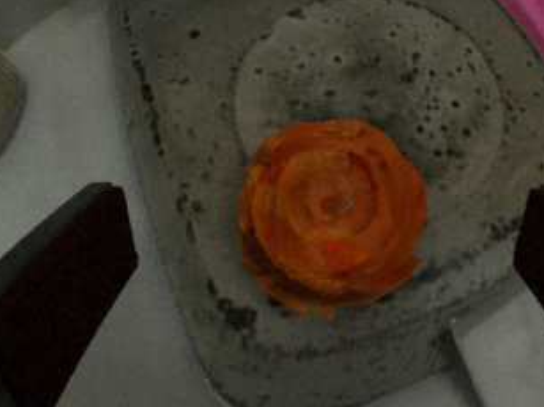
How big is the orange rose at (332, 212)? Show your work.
Real span ≈ 5.7 cm
Edges: (332, 120), (332, 320)
Span in pixels = 320 − 120 = 200 px
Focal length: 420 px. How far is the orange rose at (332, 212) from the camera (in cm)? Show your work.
Distance = focal length × real span / span in pixels = 420 × 5.7 / 200 = 12.0 cm
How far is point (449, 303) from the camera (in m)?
0.126
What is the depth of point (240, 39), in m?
0.138
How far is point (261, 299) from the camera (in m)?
0.124
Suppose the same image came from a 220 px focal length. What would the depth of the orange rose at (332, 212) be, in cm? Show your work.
Distance = focal length × real span / span in pixels = 220 × 5.7 / 200 = 6.3 cm
